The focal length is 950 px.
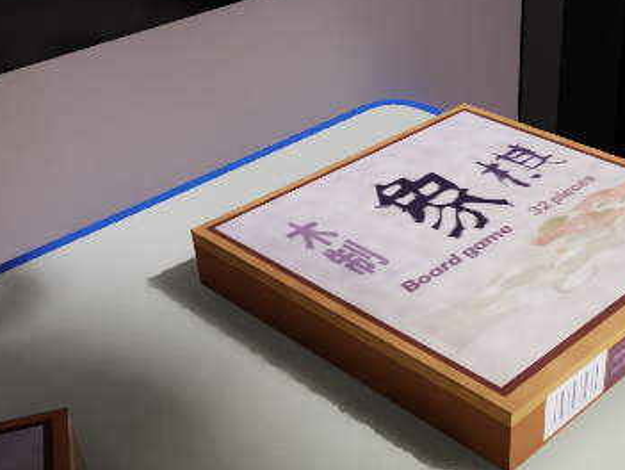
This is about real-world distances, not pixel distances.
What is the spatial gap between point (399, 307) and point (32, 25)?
0.138 m

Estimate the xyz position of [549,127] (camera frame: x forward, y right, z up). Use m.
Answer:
(0.478, 0.121, 0.055)

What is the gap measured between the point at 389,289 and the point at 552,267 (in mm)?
43

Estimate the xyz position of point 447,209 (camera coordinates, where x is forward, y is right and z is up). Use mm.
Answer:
(269, 39, 7)

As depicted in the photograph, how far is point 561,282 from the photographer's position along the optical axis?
0.233 meters

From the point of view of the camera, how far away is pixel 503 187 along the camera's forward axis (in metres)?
0.277

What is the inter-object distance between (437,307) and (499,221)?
0.145 feet

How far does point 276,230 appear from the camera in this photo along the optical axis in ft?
0.876

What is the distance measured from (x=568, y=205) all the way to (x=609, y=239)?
0.068 feet

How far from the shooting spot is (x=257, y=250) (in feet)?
0.850

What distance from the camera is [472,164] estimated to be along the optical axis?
0.956ft

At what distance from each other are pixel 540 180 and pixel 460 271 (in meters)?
0.055

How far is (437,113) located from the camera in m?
0.375

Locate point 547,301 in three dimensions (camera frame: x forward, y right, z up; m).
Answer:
(0.226, 0.057, -0.016)

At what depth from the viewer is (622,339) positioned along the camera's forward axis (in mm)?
218

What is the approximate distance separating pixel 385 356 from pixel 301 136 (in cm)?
15.9

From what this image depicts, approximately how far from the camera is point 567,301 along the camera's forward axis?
22.5 cm

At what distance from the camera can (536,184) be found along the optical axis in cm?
27.7
